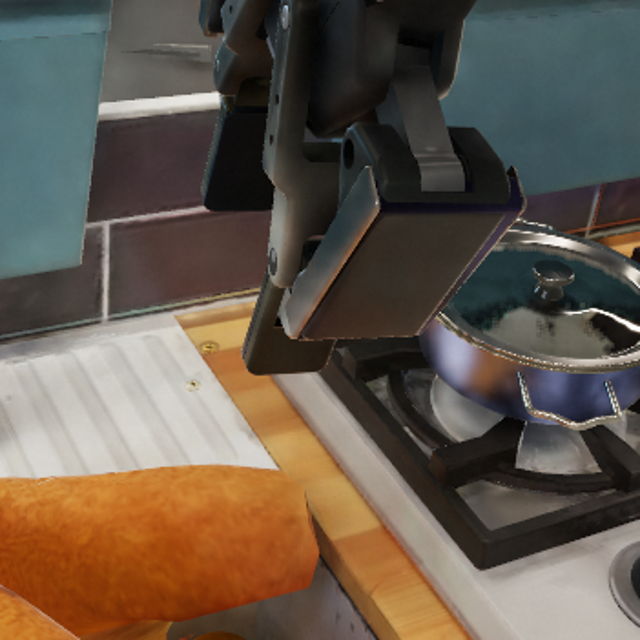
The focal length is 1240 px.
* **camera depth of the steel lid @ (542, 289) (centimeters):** 46.1
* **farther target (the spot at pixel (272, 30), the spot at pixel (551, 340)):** spot at pixel (551, 340)
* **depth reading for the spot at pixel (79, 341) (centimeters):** 52.2
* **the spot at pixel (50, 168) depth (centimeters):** 44.3
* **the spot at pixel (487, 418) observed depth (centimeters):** 47.2
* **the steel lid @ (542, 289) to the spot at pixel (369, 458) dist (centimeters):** 9.1
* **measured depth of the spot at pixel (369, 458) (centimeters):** 45.9
